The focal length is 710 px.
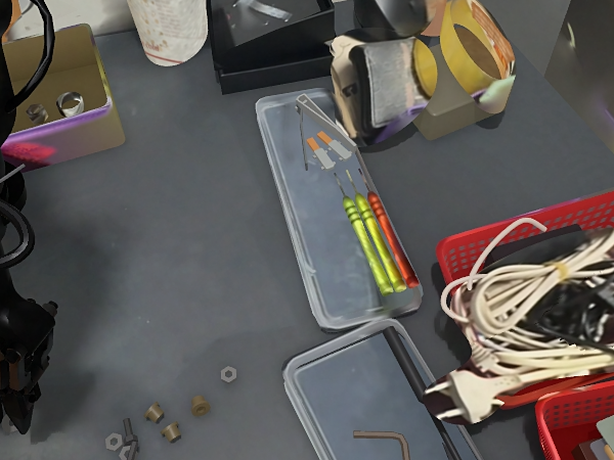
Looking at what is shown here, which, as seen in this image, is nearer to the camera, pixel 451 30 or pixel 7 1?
pixel 7 1

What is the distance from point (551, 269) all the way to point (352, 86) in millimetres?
261

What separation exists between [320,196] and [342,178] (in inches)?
1.10

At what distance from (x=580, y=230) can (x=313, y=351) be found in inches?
8.71

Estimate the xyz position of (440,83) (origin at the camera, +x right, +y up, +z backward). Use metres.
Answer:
(0.122, 0.134, -0.648)

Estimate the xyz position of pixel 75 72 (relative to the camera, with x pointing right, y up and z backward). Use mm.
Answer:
(-236, 161, -710)

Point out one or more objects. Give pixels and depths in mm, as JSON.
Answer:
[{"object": "black open box", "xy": [243, 2], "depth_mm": 729}, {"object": "clear tray", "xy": [345, 388], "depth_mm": 522}]

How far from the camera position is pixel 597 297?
0.50 m

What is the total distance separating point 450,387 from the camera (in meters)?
0.48

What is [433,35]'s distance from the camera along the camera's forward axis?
0.73 metres

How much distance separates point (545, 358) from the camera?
18.69 inches

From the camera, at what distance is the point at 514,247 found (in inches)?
21.04

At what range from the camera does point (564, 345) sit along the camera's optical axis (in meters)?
0.48

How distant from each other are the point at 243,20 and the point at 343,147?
0.602 ft

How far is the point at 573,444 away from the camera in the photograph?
0.50 m

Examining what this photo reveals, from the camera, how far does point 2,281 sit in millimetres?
386

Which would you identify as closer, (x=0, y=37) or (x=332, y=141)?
(x=0, y=37)

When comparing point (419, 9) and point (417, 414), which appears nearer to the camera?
point (417, 414)
